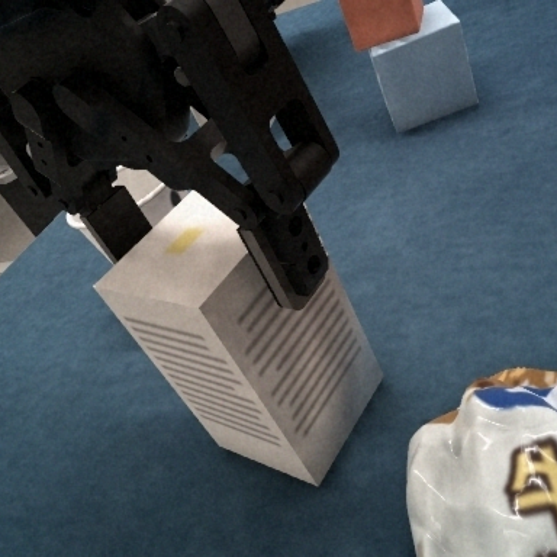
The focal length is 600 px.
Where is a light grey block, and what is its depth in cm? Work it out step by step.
Position in the image: (438, 54)
Endpoints: (378, 81), (466, 48)
Size in pixels = √((466 - 378)² + (81 - 48)²) = 94 px
Real size ≈ 6.7 cm
Depth = focal length · real size / size in pixels = 600 · 6.7 / 94 = 42.8 cm
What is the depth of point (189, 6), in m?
0.134
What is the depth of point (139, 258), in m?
0.232
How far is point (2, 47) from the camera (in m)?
0.185
